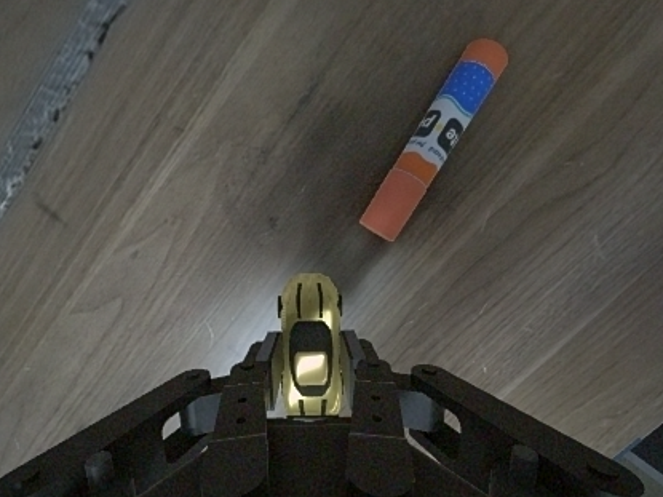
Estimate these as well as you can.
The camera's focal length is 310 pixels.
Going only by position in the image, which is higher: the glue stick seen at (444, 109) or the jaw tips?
In the image, the glue stick seen at (444, 109) appears higher than the jaw tips.
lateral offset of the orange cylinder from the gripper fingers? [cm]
The horizontal offset in the image from the tool tip to the orange cylinder is 5.5 cm right.
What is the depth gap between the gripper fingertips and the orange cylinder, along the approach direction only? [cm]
The forward distance from the fingertips along the gripper's axis to the orange cylinder is 4.2 cm.
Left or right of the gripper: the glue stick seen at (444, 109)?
For alignment with the glue stick seen at (444, 109), the direction of travel is right.
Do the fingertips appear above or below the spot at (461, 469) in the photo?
In the photo, the fingertips are above the spot at (461, 469).
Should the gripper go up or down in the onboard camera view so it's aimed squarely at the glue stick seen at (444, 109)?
To point right at the glue stick seen at (444, 109), the image-frame shift for the gripper is up.
